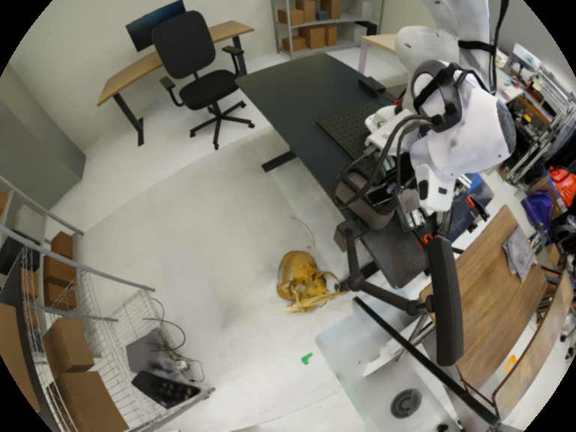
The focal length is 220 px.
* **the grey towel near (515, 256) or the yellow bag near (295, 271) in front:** the grey towel
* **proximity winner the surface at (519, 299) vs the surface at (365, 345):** the surface at (519, 299)
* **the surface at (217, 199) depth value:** 1.552 m
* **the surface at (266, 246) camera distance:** 1.371 m
